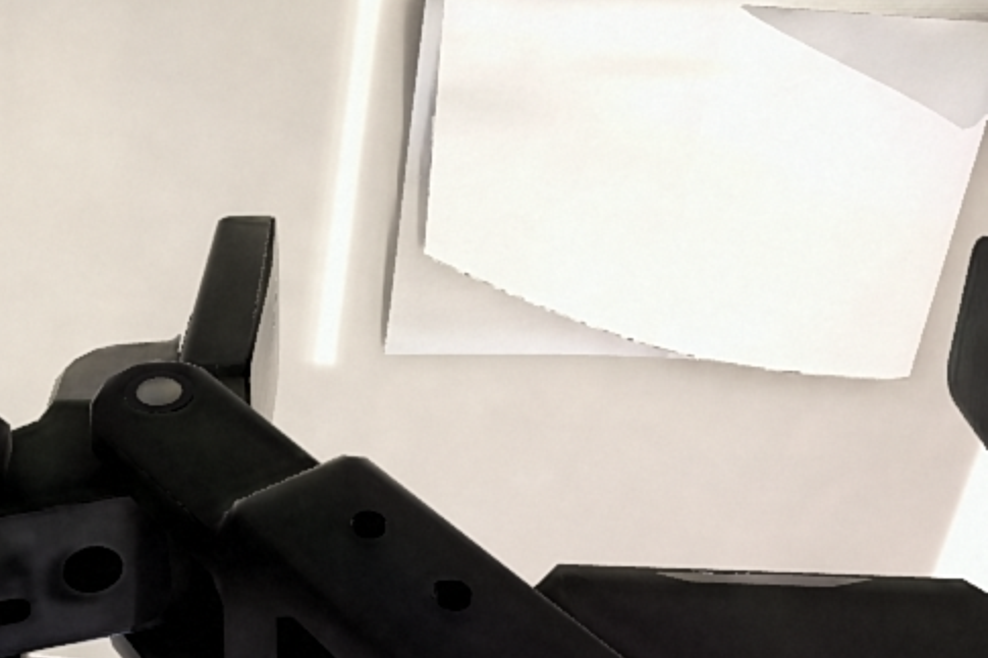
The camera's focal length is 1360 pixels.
Looking at this photo, what's the depth of the spot at pixel x=487, y=104?
a: 140 mm
b: 281 mm
b

How far forward is the spot at pixel x=508, y=200, measured from the fingertips along where the gripper points?
a: 109 mm
b: 64 mm
c: 323 mm
d: 188 mm
a

What lateral offset do the fingertips have to make up to be aligned with the spot at pixel x=487, y=104? Answer in millimeters.
Left 6 mm

